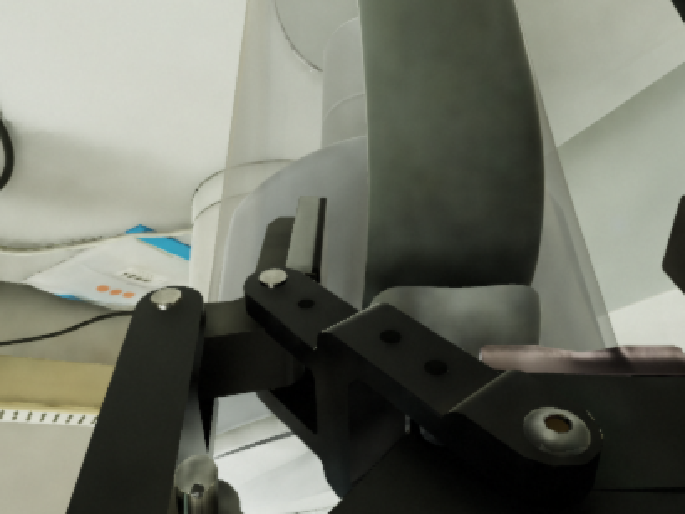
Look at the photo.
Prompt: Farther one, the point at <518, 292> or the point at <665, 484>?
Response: the point at <518, 292>

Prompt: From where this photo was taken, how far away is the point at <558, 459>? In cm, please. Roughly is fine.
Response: 7 cm

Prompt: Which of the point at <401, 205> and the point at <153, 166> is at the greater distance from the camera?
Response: the point at <153, 166>

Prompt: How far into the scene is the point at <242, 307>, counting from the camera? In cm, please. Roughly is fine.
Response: 11 cm

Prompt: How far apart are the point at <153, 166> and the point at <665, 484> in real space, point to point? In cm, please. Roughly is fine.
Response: 46 cm

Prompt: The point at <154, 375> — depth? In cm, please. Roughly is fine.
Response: 9 cm

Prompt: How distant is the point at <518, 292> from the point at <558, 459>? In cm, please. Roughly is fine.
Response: 5 cm

